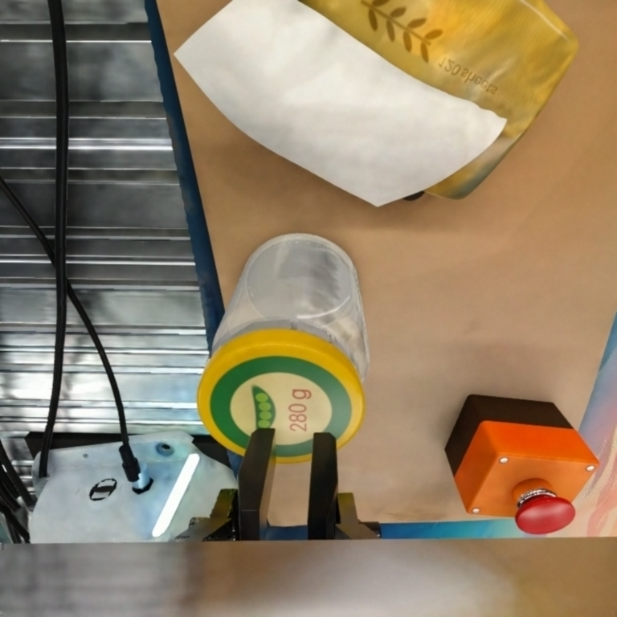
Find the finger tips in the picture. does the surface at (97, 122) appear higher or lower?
The surface at (97, 122) is higher in the picture.
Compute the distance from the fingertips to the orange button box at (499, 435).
19.6 cm away.
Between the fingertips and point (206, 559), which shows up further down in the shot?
In the shot, point (206, 559) appears further down.
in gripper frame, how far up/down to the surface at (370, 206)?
Shift 11.2 cm up.
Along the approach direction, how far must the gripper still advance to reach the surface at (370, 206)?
Looks like 10.2 cm.
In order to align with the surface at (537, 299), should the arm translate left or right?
Right, that's it.
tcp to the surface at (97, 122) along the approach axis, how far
10.4 cm from the fingertips.
